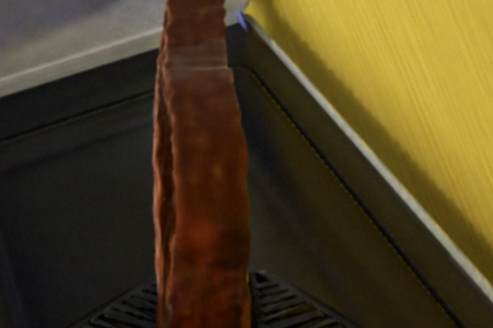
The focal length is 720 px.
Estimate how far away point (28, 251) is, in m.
0.349
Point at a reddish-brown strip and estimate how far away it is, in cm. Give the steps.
Pixel: (206, 201)
Opposite edges: (154, 190), (246, 189)
Size in pixels = sqrt((246 - 154)^2 + (190 - 189)^2) = 92 px
Real size: about 1.7 cm
Depth = focal length * real size / size in pixels = 720 * 1.7 / 92 = 13.3 cm
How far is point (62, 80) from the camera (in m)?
0.439
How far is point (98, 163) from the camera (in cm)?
38.9
